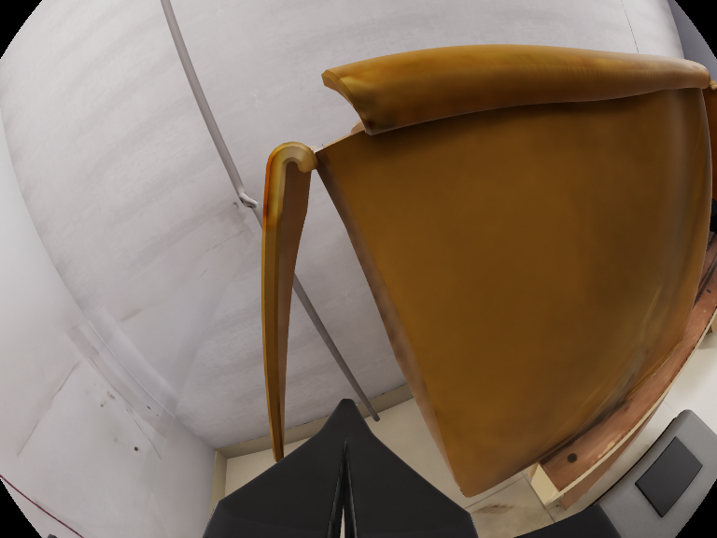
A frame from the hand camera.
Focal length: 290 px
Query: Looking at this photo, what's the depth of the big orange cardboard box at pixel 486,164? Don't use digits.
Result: sixty-five millimetres
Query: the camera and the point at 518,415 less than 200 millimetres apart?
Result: yes
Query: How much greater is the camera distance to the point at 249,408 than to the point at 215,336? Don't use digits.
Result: one hundred fifty-seven millimetres
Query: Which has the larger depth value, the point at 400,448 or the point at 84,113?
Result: the point at 400,448
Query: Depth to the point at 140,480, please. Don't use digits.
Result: five hundred eighty-eight millimetres
